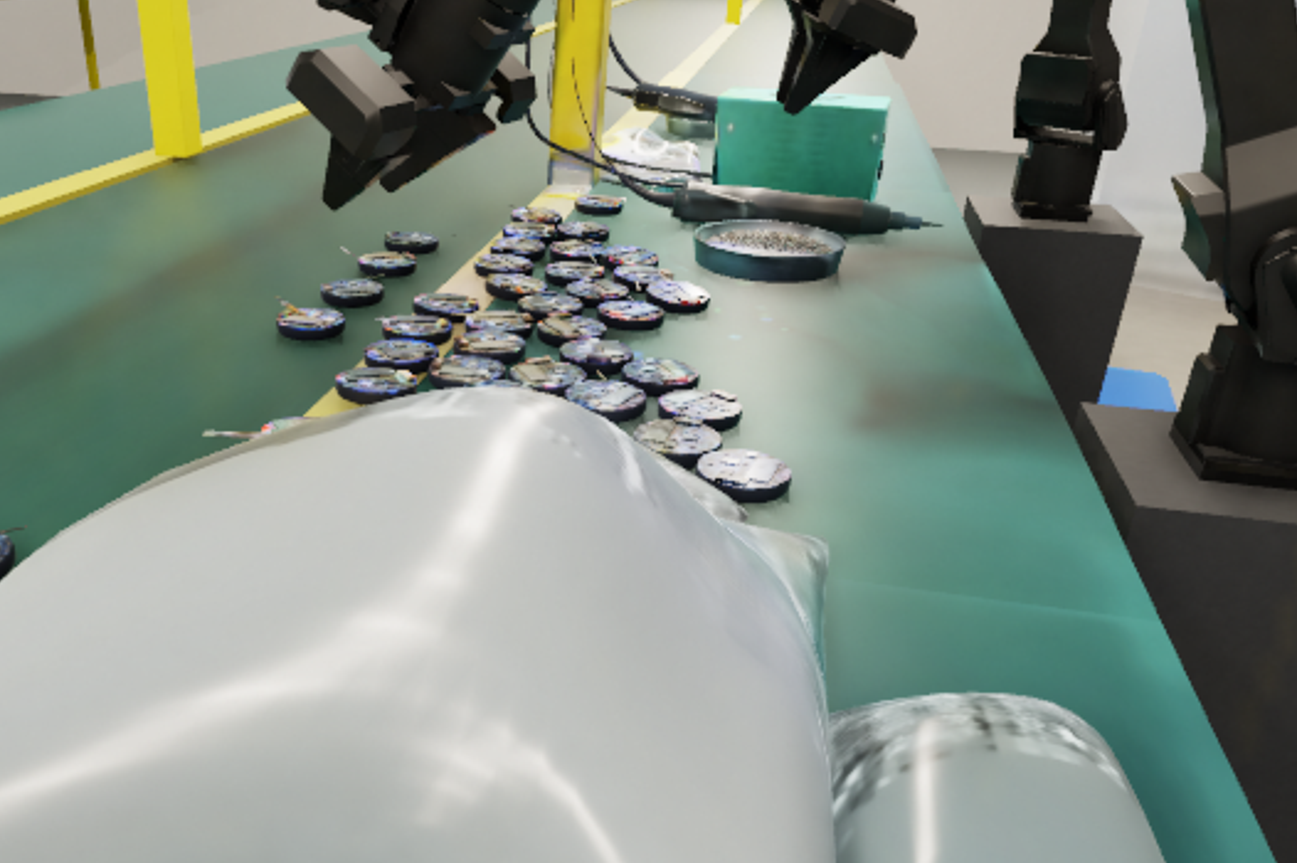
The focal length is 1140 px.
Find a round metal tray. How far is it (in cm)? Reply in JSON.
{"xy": [782, 265], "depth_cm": 86.7}
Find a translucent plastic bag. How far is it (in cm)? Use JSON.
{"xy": [491, 595], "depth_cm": 29.8}
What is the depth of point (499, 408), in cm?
37.5
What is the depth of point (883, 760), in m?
0.329
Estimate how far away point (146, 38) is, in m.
1.231
